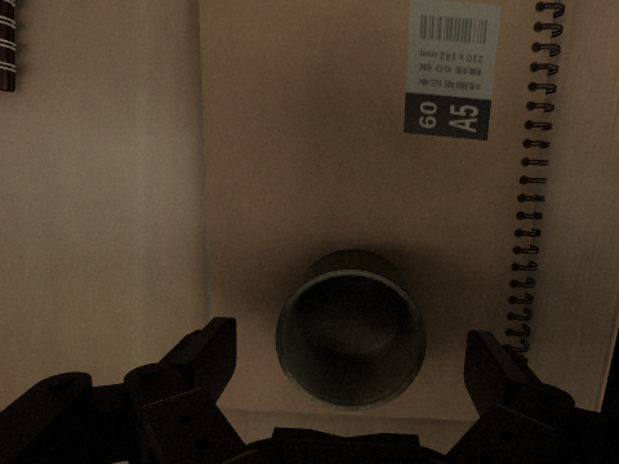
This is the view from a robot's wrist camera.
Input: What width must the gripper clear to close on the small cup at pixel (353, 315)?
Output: 5.5cm.
